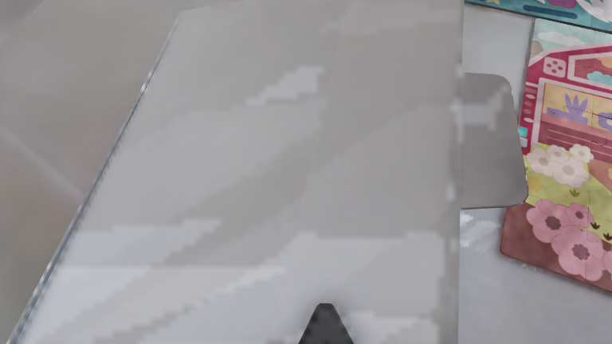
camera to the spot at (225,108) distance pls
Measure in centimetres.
17.5 centimetres, roughly.
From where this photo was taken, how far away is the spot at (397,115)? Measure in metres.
Somewhere near 0.139 metres.
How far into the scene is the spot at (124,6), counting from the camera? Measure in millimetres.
339 millimetres or so.
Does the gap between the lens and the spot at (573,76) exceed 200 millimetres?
yes
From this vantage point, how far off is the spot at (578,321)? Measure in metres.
Depth: 0.207 metres.
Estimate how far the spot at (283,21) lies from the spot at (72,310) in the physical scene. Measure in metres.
Estimated: 0.176 metres.
